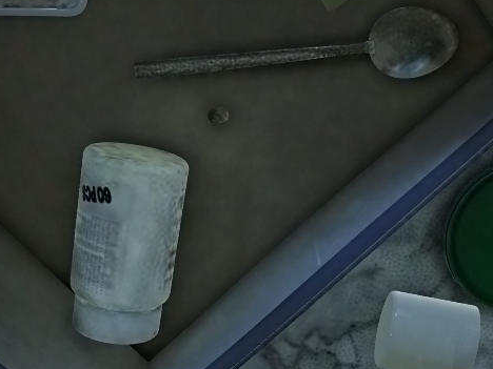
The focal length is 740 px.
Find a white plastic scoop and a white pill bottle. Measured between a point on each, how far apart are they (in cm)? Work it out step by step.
White plastic scoop: pixel (438, 355), depth ≈ 39.3 cm
White pill bottle: pixel (118, 269), depth ≈ 36.6 cm
Gap across the image ≈ 16.8 cm
Depth gap = 39.3 − 36.6 = 2.7 cm
Total distance = √(gap across the image² + depth gap²) = √(16.8² + 2.7²) = 17.0 cm
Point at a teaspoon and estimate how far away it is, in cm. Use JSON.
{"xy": [385, 43], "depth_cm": 37.6}
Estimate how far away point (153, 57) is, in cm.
38.1
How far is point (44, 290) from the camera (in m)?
0.40
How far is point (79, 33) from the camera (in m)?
0.38
